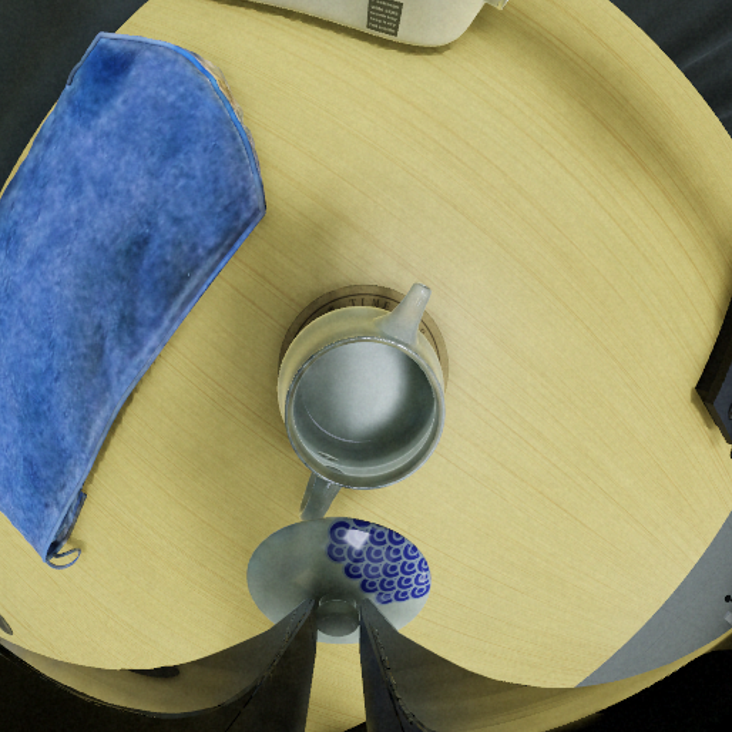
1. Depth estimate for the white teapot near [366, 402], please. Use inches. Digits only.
8.0
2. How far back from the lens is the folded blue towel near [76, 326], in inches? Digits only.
7.0
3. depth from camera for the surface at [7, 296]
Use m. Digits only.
0.155
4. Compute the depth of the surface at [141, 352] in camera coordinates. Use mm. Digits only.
193
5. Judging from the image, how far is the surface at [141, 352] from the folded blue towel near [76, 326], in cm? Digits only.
4.9
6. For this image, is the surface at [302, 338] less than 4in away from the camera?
Nope
